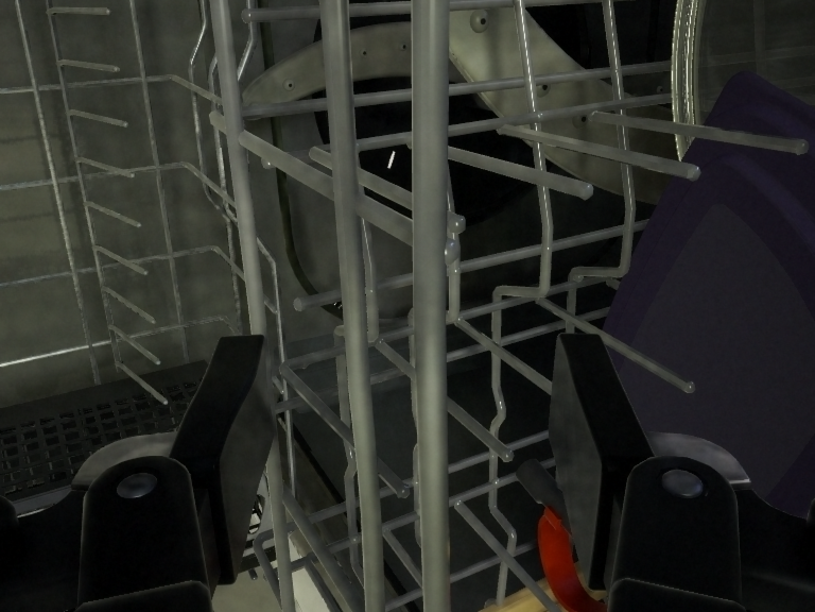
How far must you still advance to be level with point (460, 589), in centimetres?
27.1 cm
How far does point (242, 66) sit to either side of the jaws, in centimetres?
8.8 cm left
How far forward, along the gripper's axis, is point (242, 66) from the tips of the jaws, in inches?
12.2 in
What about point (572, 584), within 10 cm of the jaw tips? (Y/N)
N
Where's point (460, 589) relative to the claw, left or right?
right
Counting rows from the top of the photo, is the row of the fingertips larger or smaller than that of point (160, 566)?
smaller
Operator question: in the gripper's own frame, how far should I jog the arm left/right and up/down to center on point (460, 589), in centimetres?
3.5 cm right, 32.1 cm down
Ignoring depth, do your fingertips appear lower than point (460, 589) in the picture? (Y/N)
N
